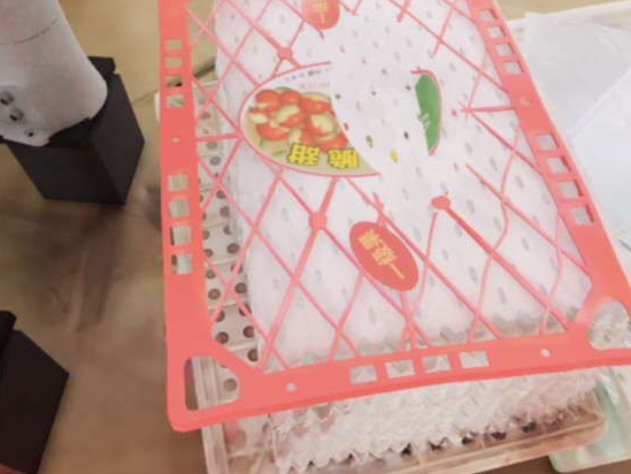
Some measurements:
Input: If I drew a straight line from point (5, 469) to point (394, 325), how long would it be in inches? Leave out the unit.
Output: 22.9
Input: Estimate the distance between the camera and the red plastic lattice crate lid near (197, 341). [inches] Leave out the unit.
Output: 13.3
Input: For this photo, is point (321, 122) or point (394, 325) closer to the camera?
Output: point (394, 325)
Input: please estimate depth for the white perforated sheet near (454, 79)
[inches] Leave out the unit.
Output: 18.2
